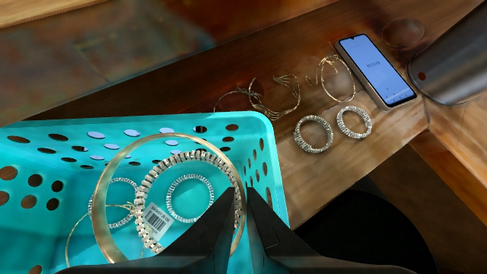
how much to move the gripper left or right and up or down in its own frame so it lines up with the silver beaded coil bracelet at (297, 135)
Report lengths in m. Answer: right 0.093, down 0.021
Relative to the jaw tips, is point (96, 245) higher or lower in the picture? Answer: Lower
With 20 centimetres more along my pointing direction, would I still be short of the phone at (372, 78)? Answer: Yes
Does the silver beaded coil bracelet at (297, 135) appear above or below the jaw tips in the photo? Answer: Above
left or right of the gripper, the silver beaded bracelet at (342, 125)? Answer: right
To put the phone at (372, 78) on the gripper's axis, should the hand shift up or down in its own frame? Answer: up
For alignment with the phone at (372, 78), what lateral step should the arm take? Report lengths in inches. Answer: right 10.3
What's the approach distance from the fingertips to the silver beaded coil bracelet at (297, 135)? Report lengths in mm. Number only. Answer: 191
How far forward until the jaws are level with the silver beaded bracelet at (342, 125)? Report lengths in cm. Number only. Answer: 21.3
